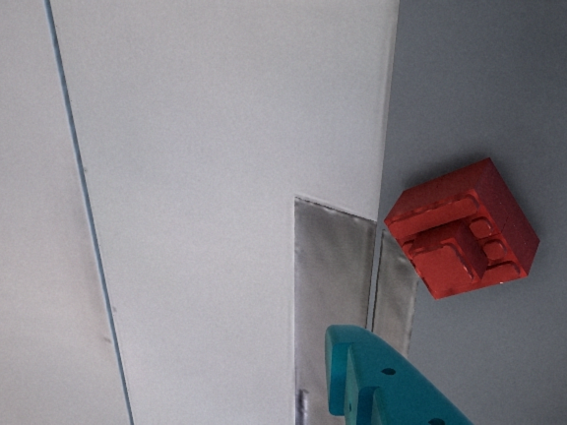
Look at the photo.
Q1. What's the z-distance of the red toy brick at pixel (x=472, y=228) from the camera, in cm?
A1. Around 20.5 cm.

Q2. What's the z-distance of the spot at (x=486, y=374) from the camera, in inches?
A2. Around 10.3 in.

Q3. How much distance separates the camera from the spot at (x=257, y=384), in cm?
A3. Around 33.7 cm.

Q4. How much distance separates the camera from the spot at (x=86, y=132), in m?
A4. Around 0.298 m.

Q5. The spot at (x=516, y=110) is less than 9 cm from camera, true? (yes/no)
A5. No.

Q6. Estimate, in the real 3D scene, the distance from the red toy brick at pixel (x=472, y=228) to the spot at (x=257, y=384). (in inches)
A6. Around 6.6 in.

